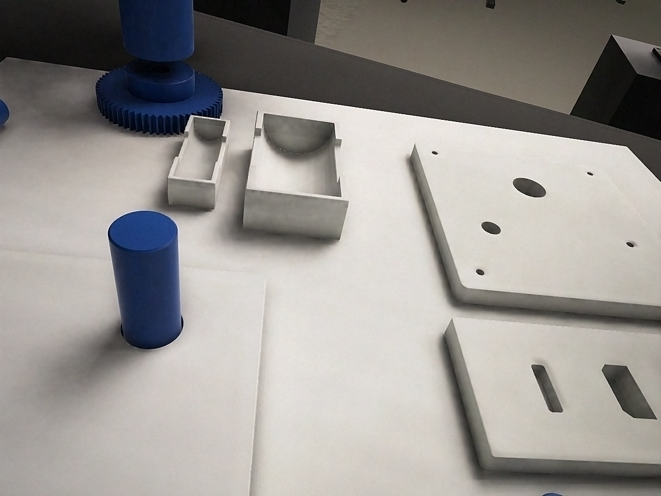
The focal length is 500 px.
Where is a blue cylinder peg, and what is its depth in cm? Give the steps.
Pixel: (141, 238)
Opposite edges: (115, 281), (179, 278)
Size in pixels = √((179 - 115)² + (281 - 278)²) = 64 px
Real size ≈ 1.5 cm
Distance = focal length × real size / size in pixels = 500 × 1.5 / 64 = 11.7 cm
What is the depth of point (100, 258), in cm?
17.7
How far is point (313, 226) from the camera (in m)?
0.202
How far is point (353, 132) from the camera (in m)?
0.281
